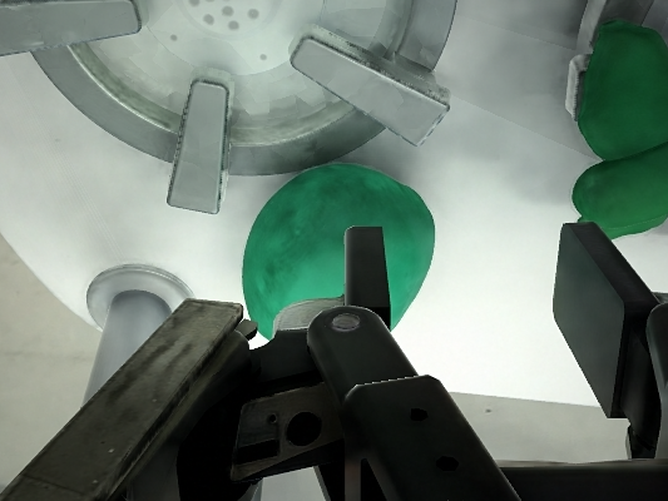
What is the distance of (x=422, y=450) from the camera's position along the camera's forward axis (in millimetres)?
92

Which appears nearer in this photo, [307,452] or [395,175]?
[307,452]

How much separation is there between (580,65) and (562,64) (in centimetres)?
2.7

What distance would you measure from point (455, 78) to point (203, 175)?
0.279ft

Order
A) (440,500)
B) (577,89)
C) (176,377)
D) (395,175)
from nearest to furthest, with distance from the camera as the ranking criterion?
1. (440,500)
2. (176,377)
3. (577,89)
4. (395,175)

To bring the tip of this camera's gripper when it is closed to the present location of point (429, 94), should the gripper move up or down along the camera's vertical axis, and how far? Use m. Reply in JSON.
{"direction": "up", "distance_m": 0.048}

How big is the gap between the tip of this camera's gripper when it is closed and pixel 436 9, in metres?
0.096

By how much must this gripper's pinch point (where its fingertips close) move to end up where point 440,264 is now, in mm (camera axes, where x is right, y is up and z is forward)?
(13, -2, 144)

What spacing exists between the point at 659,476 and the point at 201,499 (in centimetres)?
6.4

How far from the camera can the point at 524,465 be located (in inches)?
4.00

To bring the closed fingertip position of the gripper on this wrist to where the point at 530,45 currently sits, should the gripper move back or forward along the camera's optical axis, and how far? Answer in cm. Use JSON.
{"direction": "forward", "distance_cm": 8.4}

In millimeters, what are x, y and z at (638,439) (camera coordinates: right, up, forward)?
(49, -30, 136)

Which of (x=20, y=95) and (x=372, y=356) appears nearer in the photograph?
(x=372, y=356)

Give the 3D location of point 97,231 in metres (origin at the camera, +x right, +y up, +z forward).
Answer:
(-0.089, 0.007, 0.312)

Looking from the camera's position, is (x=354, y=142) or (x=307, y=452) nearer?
(x=307, y=452)

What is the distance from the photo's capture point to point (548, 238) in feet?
1.007

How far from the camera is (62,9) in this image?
22.7cm

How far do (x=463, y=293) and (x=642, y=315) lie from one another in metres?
0.191

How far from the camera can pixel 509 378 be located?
0.358m

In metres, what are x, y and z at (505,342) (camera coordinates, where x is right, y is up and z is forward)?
(0.070, -0.038, 0.344)

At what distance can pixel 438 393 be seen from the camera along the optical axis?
102 millimetres

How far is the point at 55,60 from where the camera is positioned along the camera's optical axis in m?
0.253

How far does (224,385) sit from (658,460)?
0.056 m

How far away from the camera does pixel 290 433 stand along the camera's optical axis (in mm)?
124

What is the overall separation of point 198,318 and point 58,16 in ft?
0.472

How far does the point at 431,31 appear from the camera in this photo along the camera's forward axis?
243 millimetres

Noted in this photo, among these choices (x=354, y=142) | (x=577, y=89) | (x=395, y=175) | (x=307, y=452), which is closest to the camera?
(x=307, y=452)
